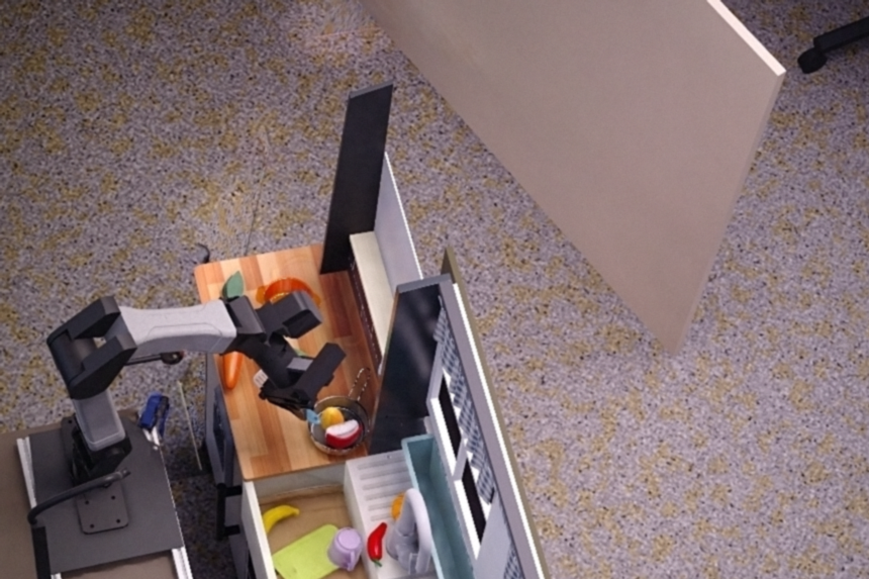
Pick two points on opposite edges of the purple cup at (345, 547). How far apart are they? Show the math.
Actual size: about 6.7 cm
Edges: (336, 566), (355, 529)
Size in the image = sqrt((355 - 336)^2 + (566 - 529)^2) = 42 px
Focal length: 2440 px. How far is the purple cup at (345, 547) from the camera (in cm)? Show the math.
Depth = focal length * actual size / size in the image = 2440 * 6.7 / 42 = 389.2 cm
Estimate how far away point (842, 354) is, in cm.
462.9
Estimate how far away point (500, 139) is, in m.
4.682
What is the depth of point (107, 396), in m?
3.482
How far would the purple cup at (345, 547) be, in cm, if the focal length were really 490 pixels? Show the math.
Depth = focal length * actual size / size in the image = 490 * 6.7 / 42 = 78.2 cm
